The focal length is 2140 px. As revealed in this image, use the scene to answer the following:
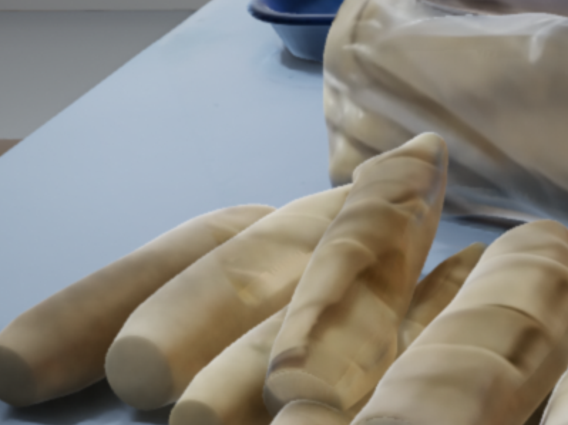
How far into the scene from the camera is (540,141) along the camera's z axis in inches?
26.51

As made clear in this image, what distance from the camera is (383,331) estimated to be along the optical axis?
0.567m

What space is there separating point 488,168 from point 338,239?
12.5 cm

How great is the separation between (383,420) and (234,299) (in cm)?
12.5

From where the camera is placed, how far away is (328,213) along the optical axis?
2.126 ft

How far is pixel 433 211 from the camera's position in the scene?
24.25 inches

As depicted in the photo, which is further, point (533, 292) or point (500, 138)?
point (500, 138)

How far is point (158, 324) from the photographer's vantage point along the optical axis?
0.590m

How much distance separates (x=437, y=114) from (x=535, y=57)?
0.055 metres

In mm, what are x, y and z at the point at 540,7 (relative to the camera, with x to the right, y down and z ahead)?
(85, -68, 708)

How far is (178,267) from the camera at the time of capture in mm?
639

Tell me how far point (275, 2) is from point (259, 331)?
388 mm

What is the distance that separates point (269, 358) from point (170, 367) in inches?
1.30

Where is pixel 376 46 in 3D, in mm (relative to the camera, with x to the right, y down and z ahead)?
(32, -57, 736)

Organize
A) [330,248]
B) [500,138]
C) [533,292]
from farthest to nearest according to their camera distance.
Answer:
[500,138]
[330,248]
[533,292]

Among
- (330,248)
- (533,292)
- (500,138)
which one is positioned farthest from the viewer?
(500,138)

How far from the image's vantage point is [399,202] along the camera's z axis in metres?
0.605

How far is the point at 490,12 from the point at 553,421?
0.261m

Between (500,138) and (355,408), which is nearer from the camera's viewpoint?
(355,408)

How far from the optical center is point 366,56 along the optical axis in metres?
0.741

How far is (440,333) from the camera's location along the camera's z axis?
520 mm

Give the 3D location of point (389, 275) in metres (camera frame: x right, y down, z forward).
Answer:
(0.029, 0.017, 0.582)
